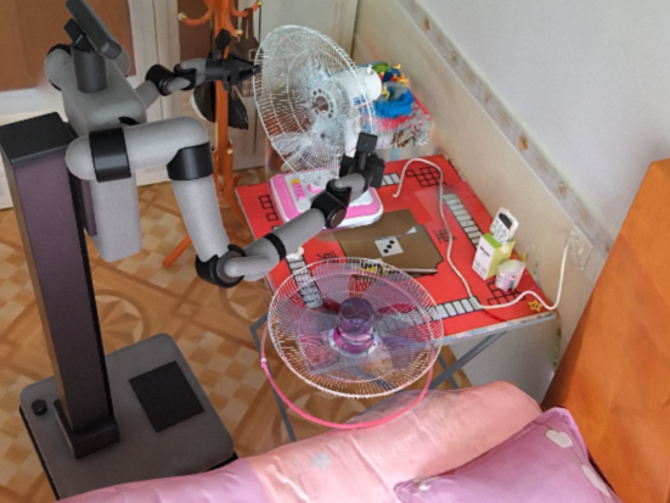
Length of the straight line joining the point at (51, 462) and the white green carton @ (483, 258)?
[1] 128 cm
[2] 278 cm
[1] 128 cm
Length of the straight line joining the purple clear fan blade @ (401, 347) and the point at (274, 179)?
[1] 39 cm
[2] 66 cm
[2] 66 cm
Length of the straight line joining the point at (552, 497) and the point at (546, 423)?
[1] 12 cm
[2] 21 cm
[2] 21 cm
